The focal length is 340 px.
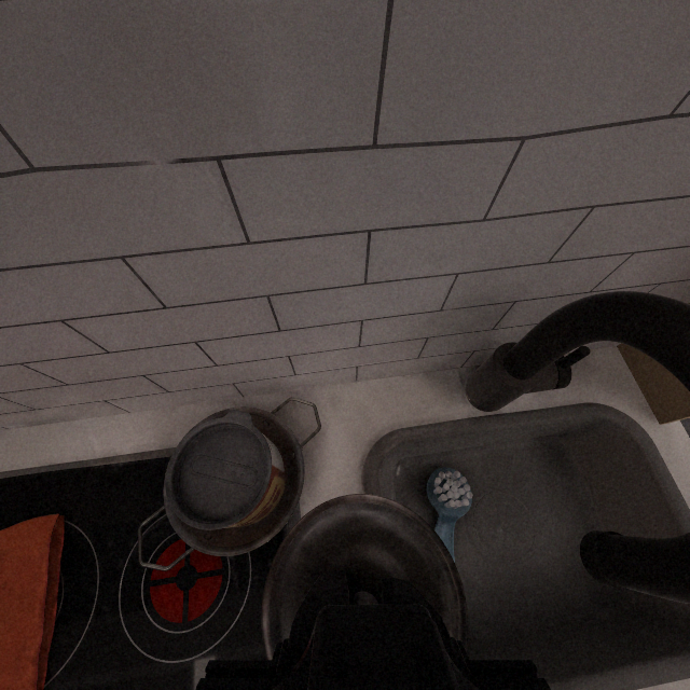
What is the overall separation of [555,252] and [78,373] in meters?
0.289

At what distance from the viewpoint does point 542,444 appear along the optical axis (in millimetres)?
346

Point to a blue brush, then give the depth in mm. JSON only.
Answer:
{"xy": [445, 490], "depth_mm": 303}

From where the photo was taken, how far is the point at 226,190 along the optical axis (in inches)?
4.49

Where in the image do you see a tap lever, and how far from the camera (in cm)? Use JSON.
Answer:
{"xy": [565, 375], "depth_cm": 25.8}

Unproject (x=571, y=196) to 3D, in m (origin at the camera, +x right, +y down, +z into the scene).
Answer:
(0.094, -0.061, 0.140)

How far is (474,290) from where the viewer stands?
19.5 cm

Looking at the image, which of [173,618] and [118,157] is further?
[173,618]

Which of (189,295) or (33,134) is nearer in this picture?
(33,134)

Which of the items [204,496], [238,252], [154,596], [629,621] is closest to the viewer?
[238,252]

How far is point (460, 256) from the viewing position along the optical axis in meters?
0.165

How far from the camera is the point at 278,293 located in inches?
6.70

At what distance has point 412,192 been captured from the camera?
0.414 feet

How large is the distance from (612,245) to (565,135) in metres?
0.090

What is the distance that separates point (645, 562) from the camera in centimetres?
14.9

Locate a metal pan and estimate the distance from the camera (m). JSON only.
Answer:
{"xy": [268, 423], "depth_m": 0.262}

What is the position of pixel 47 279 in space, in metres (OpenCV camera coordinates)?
(-0.122, -0.027, 0.139)

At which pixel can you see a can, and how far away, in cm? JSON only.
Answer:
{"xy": [274, 490], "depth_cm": 22.3}

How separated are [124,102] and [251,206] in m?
0.043

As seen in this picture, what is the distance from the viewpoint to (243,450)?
22.3cm

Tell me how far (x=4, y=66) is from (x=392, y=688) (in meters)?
0.153
